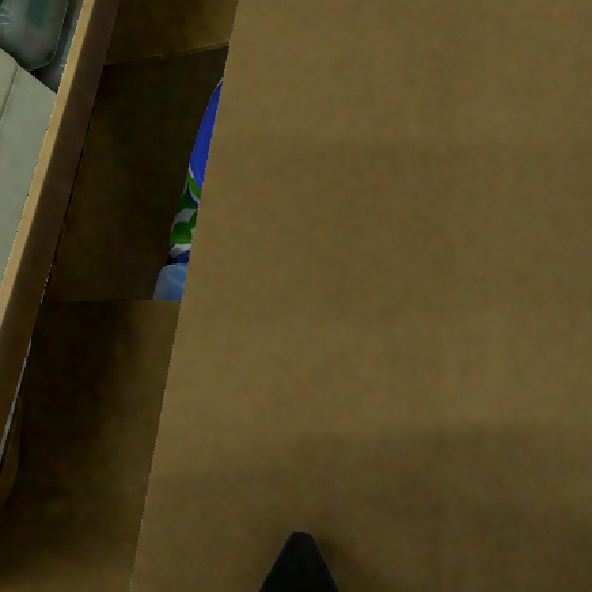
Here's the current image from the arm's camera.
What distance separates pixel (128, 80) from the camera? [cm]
28.5 centimeters
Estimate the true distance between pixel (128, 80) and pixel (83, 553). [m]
0.245 meters
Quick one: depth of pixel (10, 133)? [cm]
34.3 centimeters
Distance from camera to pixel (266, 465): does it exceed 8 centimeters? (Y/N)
Y
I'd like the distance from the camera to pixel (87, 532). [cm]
19.2 centimeters
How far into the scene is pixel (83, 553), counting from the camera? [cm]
18.8 centimeters
